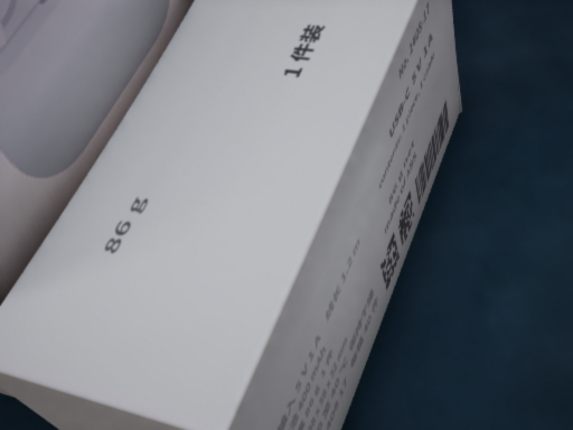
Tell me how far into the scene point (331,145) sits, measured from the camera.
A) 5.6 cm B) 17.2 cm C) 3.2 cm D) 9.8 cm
B)
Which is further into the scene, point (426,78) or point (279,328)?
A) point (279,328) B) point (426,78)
B)
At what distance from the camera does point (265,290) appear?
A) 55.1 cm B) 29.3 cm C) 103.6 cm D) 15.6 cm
D)
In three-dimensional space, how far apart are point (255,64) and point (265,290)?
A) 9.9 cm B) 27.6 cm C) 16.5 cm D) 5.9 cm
D)
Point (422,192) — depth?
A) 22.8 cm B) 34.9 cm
A)
